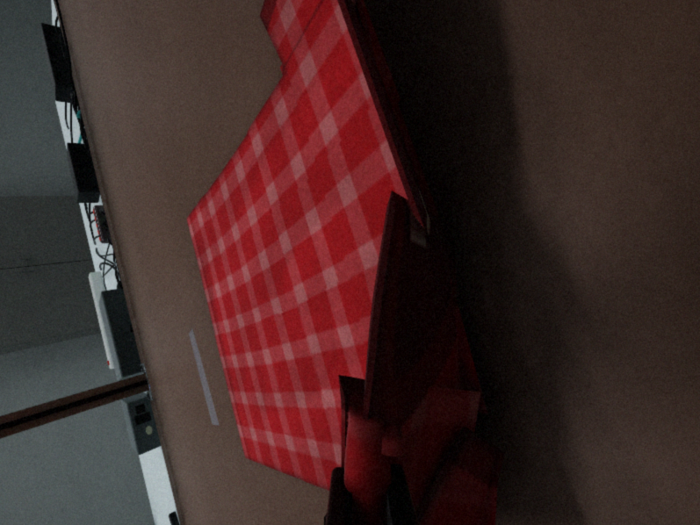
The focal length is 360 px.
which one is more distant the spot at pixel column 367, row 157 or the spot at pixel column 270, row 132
the spot at pixel column 270, row 132

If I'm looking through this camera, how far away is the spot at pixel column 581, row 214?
12.7 centimetres

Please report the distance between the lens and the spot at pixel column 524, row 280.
14.4 centimetres

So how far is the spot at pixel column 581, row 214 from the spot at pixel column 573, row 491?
11.0 centimetres

